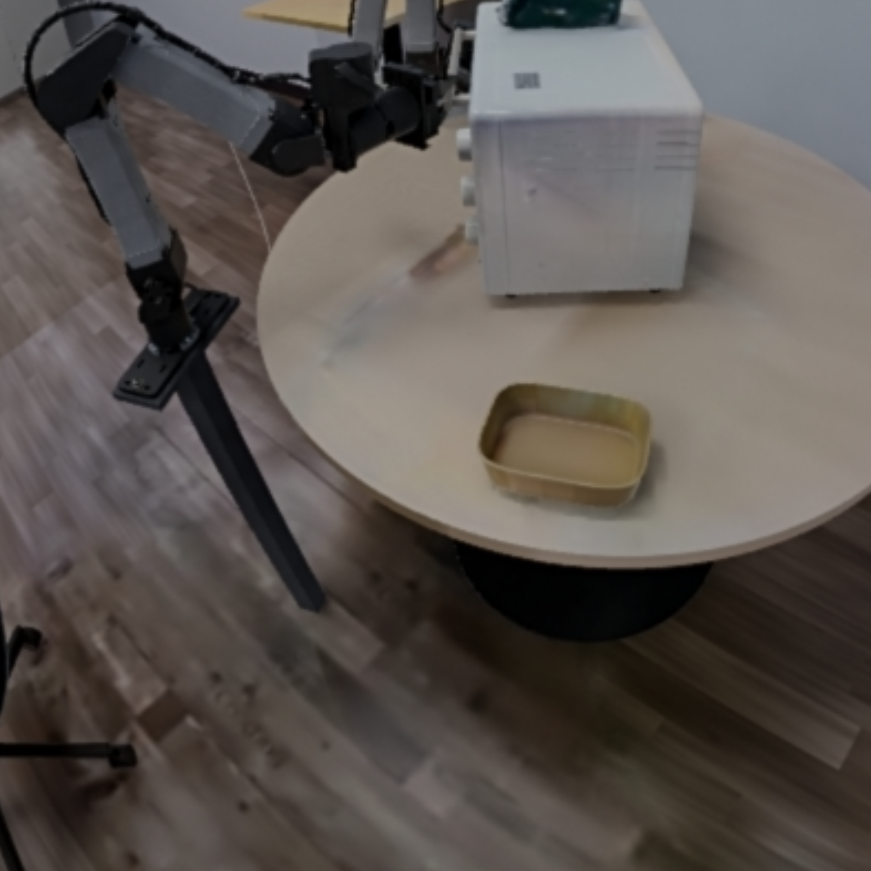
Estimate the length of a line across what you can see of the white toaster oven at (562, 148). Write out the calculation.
Actual size ≈ 27.1 cm
Opposite edges: (456, 150), (699, 146)
Apparent size = √((699 - 456)² + (150 - 146)²) = 243 px
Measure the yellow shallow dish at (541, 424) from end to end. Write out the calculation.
Actual size ≈ 17.1 cm
Opposite edges: (480, 429), (647, 457)
Apparent size = √((647 - 480)² + (457 - 429)²) = 169 px
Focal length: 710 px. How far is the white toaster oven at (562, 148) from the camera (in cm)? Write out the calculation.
Distance = focal length · actual size / apparent size = 710 · 27.1 / 243 = 79.2 cm
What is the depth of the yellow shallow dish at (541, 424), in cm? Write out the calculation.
Distance = focal length · actual size / apparent size = 710 · 17.1 / 169 = 71.8 cm
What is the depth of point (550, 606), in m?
1.36
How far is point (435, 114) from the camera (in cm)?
81.2
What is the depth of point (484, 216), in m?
0.81
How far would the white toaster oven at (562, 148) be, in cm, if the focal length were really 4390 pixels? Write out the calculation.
Distance = focal length · actual size / apparent size = 4390 · 27.1 / 243 = 489.6 cm
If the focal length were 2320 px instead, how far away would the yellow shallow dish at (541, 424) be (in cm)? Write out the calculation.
Distance = focal length · actual size / apparent size = 2320 · 17.1 / 169 = 234.7 cm
